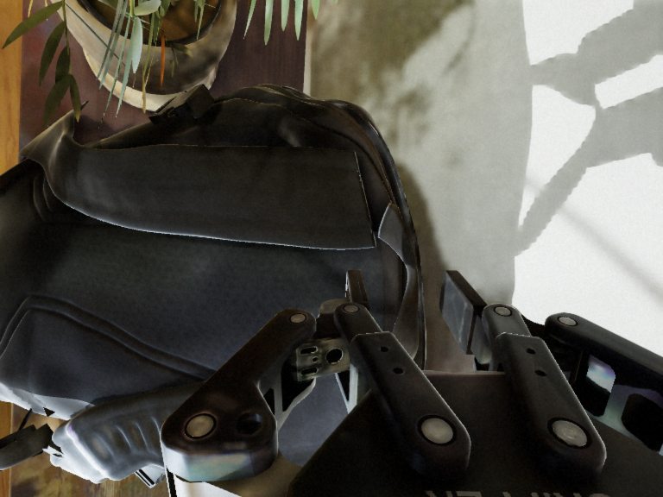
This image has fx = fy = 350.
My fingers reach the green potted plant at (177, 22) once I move 7.4in to the left, 6.9in up and 9.7in forward.
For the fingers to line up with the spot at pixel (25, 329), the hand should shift 11.6in to the left.
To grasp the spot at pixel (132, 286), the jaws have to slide left.
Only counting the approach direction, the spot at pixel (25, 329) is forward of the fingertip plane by 4.1in.
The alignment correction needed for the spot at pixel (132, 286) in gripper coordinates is 7.6in to the left and 1.8in down.
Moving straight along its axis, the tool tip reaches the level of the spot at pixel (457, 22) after 6.4in.
